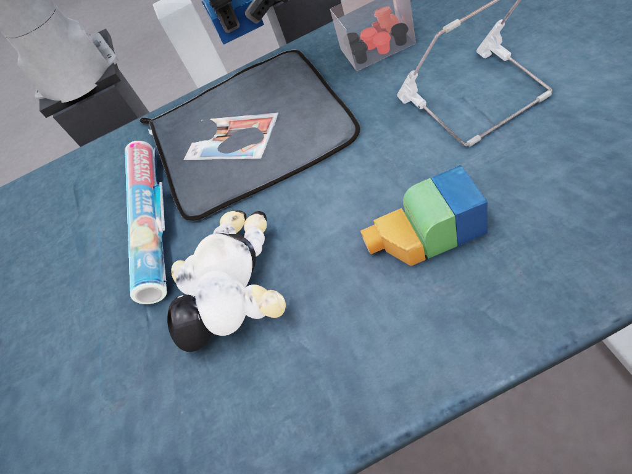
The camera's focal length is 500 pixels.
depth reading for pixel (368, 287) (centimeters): 59.2
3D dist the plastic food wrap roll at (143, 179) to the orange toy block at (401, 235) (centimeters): 40.9
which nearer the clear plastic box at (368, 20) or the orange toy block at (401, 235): orange toy block
